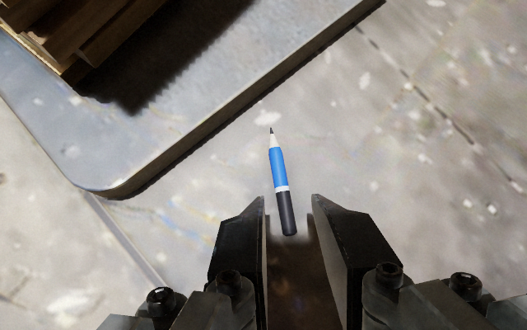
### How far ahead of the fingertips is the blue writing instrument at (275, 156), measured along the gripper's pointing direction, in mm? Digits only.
42

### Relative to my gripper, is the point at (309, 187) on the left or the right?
right

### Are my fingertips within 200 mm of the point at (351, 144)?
Yes.

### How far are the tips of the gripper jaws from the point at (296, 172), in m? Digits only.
0.05

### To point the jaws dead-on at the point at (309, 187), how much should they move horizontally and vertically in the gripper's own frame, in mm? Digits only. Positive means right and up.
(15, -11)

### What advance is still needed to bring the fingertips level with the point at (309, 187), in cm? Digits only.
4

